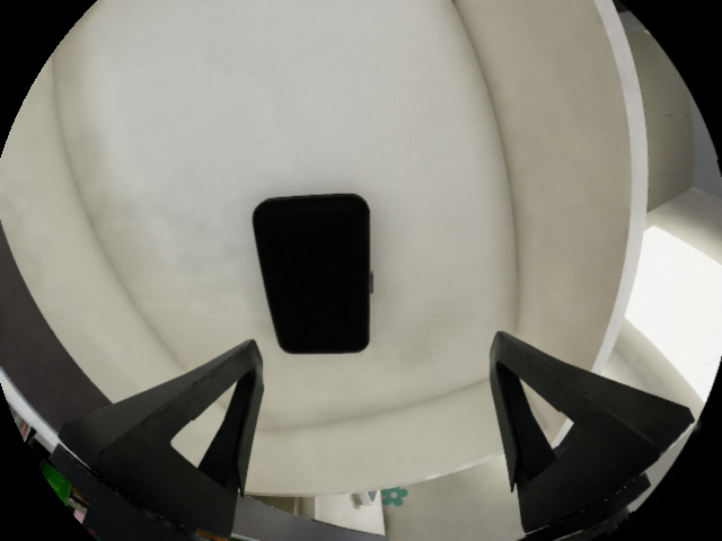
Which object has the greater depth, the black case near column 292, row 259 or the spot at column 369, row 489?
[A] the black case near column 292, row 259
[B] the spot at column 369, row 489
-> [B]
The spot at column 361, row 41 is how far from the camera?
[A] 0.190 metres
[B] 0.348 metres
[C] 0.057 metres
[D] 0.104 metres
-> [D]
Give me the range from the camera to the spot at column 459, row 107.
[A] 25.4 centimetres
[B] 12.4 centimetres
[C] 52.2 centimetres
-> [B]
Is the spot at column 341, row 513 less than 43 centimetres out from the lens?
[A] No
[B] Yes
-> [B]
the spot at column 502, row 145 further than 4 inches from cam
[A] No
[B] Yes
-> [B]
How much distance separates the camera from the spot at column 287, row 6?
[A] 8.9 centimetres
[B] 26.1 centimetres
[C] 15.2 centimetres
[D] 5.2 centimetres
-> [A]
